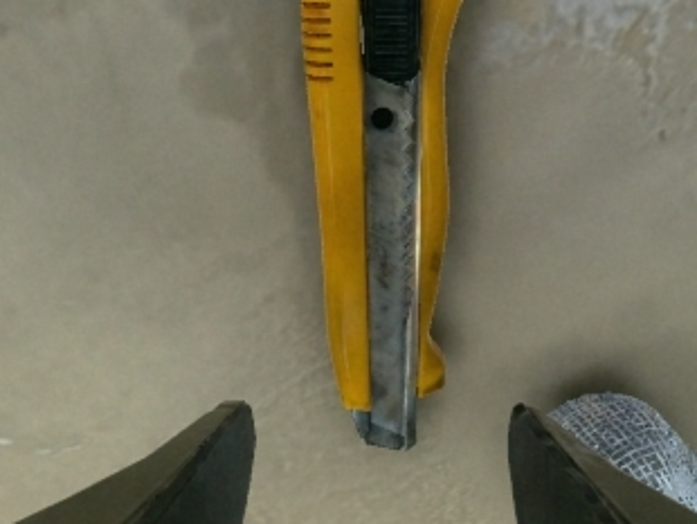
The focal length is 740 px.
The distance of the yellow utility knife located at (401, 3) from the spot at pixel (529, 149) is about 2.0 in.
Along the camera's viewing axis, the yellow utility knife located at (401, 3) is 5.7 in out.
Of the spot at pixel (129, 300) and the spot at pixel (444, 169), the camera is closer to the spot at pixel (444, 169).
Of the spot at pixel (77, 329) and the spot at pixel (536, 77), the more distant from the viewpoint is the spot at pixel (77, 329).
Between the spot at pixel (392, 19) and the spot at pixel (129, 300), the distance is 4.1 in.
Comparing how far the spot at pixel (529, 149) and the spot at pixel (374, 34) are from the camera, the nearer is the spot at pixel (374, 34).
